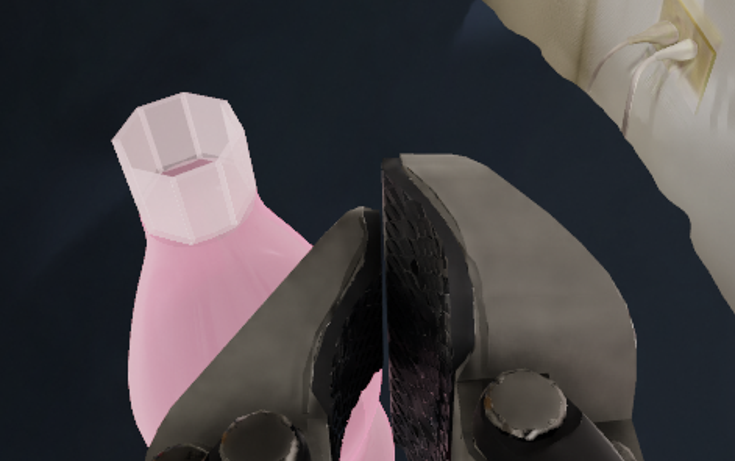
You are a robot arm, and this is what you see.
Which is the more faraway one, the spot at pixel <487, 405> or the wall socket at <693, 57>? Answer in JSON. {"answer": "wall socket at <693, 57>"}
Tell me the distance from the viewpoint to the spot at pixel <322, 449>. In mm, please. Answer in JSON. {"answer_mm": 90}
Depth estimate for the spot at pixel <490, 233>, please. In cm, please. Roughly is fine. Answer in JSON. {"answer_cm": 9}
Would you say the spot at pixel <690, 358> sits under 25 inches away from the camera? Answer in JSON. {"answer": true}
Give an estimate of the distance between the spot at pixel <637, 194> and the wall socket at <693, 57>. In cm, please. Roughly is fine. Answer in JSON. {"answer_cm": 48}
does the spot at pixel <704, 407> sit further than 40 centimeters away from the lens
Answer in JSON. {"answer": false}
